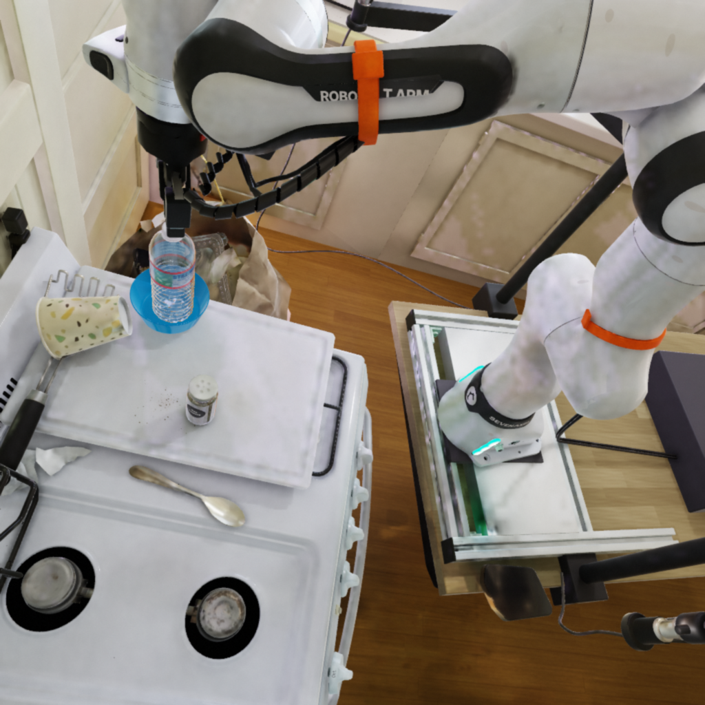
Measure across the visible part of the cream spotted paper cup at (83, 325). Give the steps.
Actual size ≈ 7.6 cm
Opposite edges: (83, 297), (84, 350)
Size in pixels = √((84 − 83)² + (350 − 297)²) = 53 px
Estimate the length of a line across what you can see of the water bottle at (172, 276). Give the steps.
Actual size ≈ 6.1 cm
Opposite edges: (150, 276), (194, 276)
Size in pixels = 194 − 150 = 44 px
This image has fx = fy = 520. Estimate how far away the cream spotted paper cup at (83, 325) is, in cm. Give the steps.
Depth = focal length × actual size / size in pixels = 520 × 7.6 / 53 = 74.6 cm
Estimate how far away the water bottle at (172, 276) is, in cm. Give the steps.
Depth = focal length × actual size / size in pixels = 520 × 6.1 / 44 = 72.1 cm
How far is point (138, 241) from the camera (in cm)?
110.8
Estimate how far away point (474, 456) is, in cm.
97.5
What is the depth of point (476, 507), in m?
0.960
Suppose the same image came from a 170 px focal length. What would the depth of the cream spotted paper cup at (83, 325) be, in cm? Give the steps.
Depth = focal length × actual size / size in pixels = 170 × 7.6 / 53 = 24.4 cm
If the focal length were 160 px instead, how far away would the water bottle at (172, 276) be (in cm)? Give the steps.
Depth = focal length × actual size / size in pixels = 160 × 6.1 / 44 = 22.2 cm
